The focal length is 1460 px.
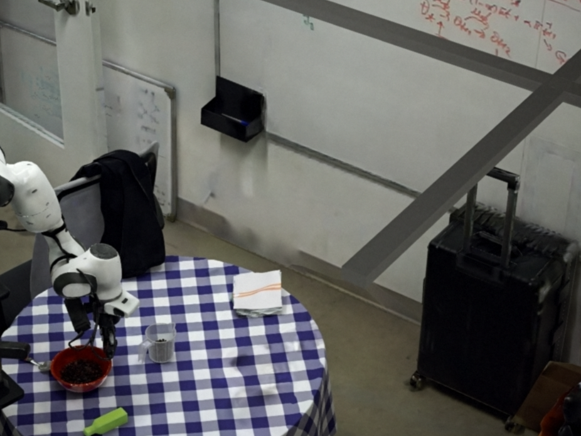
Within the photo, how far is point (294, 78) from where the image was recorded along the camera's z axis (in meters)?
5.078

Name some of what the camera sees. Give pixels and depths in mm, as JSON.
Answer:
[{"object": "clear plastic cup", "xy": [157, 334], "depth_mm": 4050}, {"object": "red bowl", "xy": [56, 367], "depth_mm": 3950}, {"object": "white towel", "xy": [260, 286], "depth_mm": 4268}, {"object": "black garment", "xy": [136, 255], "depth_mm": 4282}, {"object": "black suitcase", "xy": [494, 299], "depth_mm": 4638}]

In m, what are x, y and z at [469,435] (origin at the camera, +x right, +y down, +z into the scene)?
(0.593, 0.724, 4.865)

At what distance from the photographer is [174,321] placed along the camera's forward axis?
4.174 metres

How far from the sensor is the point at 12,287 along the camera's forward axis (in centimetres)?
469.6

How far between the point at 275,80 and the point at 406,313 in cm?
98.0

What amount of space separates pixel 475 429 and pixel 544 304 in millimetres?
559

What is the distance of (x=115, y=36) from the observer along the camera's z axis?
552.8 cm

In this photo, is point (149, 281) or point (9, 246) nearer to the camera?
point (149, 281)

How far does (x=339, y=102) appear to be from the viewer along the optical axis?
5011 mm

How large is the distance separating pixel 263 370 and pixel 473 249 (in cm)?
96.0

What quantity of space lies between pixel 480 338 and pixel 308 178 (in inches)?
36.92

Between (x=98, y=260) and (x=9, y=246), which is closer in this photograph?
(x=98, y=260)

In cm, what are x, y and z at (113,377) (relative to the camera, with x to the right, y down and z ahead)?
(-48.1, 43.4, 398.0)

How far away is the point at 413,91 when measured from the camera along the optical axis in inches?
188.84

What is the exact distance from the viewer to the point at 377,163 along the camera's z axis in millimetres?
5044

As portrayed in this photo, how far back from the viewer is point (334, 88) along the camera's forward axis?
499.4cm
